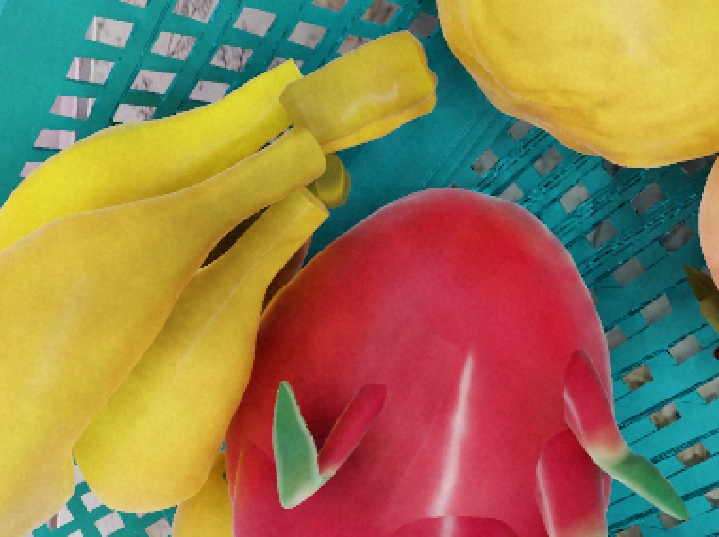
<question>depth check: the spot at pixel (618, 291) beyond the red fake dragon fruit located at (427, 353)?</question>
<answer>yes</answer>
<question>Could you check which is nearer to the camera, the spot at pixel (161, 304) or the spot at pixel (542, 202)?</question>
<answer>spot at pixel (161, 304)</answer>
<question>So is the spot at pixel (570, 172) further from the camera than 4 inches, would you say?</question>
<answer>yes</answer>
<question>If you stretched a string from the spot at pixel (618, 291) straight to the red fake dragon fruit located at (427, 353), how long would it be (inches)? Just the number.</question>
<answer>2.7</answer>
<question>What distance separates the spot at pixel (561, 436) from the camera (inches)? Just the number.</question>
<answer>6.0</answer>
